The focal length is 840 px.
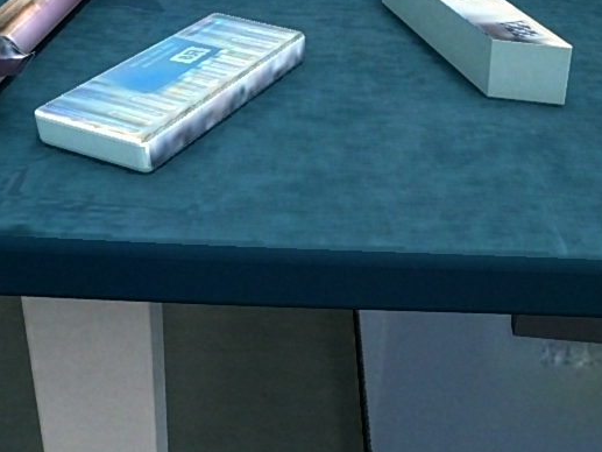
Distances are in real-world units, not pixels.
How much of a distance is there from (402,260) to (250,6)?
26.7 cm

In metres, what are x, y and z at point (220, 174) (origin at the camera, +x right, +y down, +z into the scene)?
(-0.031, -0.020, 0.328)

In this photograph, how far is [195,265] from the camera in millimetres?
291

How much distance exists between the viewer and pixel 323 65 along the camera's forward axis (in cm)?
43.1

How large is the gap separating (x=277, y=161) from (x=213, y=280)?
0.067m

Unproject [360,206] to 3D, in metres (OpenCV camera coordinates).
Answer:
(0.022, -0.007, 0.312)

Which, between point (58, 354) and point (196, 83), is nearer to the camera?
point (196, 83)

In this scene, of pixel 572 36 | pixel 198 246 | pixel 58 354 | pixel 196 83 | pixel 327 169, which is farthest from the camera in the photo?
pixel 58 354

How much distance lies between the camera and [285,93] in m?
0.398

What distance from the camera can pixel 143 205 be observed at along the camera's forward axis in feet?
1.000

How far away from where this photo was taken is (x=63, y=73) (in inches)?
15.85

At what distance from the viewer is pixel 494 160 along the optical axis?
351 mm

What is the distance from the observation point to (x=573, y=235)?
0.303 meters

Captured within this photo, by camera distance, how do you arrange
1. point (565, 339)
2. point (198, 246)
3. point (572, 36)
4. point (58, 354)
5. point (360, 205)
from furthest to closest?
1. point (565, 339)
2. point (58, 354)
3. point (572, 36)
4. point (360, 205)
5. point (198, 246)

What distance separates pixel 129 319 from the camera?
53.5cm

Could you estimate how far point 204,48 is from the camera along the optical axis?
0.401m

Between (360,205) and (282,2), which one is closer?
(360,205)

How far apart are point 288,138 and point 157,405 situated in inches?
11.80

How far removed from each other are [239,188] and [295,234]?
0.038 meters

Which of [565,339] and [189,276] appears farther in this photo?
[565,339]

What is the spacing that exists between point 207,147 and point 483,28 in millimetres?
150

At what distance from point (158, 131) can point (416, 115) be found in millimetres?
123

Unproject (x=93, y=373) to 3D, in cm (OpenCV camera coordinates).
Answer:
(-13.7, 9.7, 55.9)
